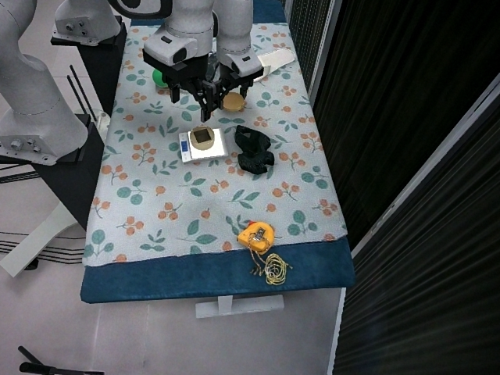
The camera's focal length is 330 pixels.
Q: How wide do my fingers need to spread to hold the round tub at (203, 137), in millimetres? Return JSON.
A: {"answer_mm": 67}
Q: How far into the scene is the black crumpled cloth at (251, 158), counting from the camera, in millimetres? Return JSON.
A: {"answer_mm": 889}
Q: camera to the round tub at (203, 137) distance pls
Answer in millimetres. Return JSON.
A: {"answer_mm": 910}
